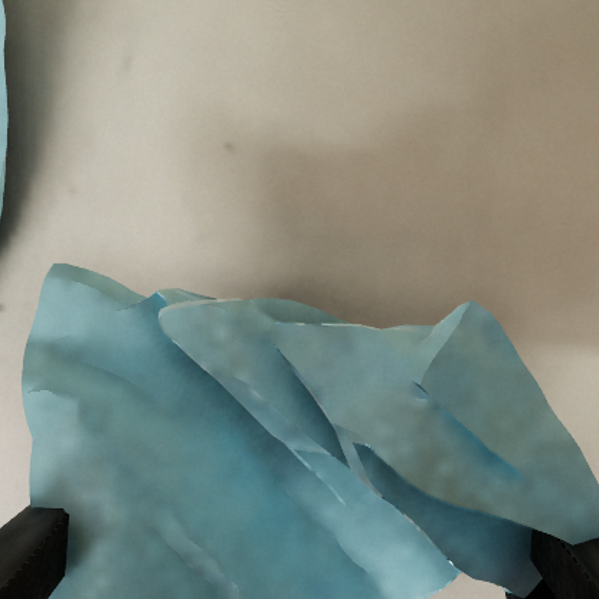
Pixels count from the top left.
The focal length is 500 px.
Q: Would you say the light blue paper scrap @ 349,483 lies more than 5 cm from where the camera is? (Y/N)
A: Y
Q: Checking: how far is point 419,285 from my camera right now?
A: 10.9 cm
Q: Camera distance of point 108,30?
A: 10.0 cm
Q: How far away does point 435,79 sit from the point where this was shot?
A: 9.9 cm
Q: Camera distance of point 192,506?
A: 7.8 cm
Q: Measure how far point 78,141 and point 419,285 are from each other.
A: 8.0 cm
